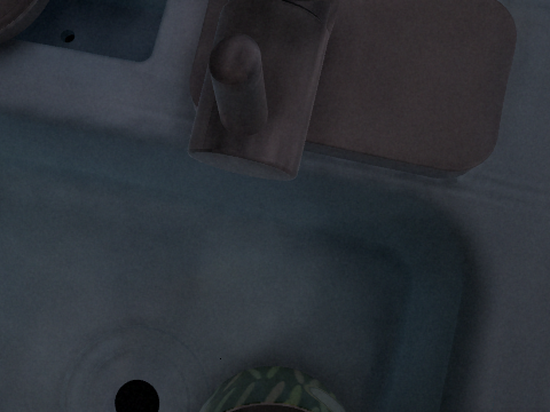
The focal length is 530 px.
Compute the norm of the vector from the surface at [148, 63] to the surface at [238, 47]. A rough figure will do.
9 centimetres

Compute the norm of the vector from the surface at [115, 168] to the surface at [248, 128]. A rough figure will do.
10 centimetres

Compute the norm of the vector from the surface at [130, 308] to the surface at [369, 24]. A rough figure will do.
14 centimetres

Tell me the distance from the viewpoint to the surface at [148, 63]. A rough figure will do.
16 centimetres

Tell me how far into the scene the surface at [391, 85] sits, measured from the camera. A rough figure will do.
15 centimetres

